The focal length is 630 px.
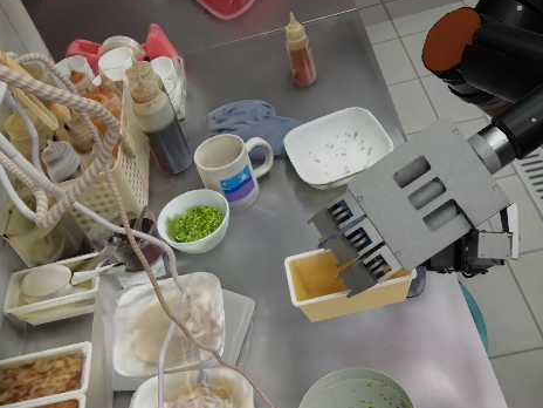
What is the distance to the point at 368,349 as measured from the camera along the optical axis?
765mm

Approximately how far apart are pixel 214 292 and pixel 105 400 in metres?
0.19

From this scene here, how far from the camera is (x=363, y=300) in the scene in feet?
2.30

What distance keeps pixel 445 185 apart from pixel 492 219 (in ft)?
4.59

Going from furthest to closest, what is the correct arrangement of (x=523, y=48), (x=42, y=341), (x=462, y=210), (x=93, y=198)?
(x=93, y=198), (x=42, y=341), (x=523, y=48), (x=462, y=210)

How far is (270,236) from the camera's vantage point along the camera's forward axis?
3.071 ft

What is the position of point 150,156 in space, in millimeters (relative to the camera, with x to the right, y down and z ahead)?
(-220, -85, 1141)

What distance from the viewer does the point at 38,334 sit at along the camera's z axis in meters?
0.88

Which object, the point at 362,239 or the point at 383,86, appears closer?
the point at 362,239

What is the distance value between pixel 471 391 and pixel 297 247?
0.32 m

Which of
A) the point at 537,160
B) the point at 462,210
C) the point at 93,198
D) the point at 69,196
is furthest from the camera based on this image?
the point at 537,160

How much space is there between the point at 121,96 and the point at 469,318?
0.68 metres

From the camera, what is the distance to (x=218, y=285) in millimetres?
817

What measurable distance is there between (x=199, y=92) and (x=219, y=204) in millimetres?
376

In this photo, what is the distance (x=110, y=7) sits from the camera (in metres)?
1.61

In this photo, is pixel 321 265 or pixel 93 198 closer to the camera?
pixel 321 265

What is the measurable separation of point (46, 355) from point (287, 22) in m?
0.88

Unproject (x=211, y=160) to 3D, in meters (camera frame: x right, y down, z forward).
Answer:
(-0.097, -0.070, 1.010)

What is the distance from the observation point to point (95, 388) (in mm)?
750

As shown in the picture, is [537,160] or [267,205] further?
[537,160]

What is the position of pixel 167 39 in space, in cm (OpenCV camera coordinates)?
(-21.0, -33.2, 129.2)

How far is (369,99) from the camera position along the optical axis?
3.652 feet

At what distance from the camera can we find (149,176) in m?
1.10
